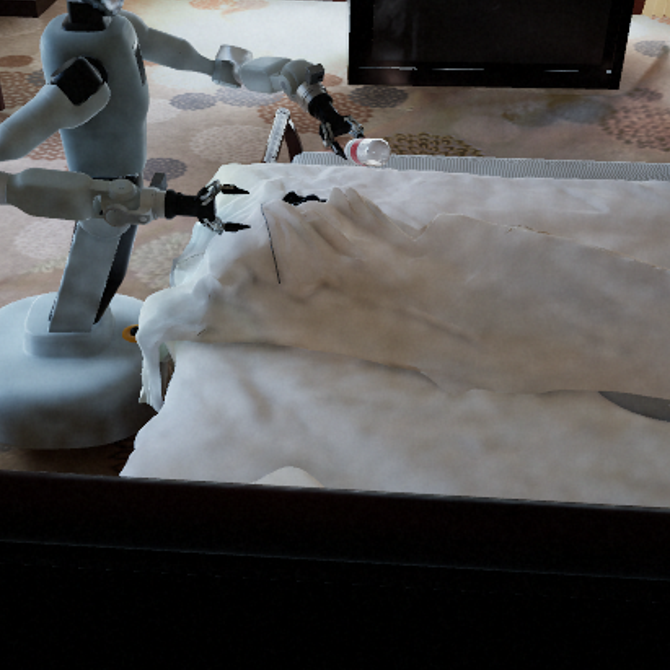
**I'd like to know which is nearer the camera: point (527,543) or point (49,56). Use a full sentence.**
Point (527,543) and point (49,56) differ in depth, and the closer of them is point (527,543).

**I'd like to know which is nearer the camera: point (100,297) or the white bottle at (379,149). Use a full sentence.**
Point (100,297) and the white bottle at (379,149) differ in depth, and the closer of them is the white bottle at (379,149).

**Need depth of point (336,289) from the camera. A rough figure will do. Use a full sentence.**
As far as I can tell, point (336,289) is 8 ft from the camera.

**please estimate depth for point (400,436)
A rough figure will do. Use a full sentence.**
The range from the camera to point (400,436) is 7 ft.

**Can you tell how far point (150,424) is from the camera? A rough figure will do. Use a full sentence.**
The distance between the lens and point (150,424) is 7 ft.

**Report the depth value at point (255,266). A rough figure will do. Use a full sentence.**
In camera coordinates, point (255,266) has a depth of 7 ft.

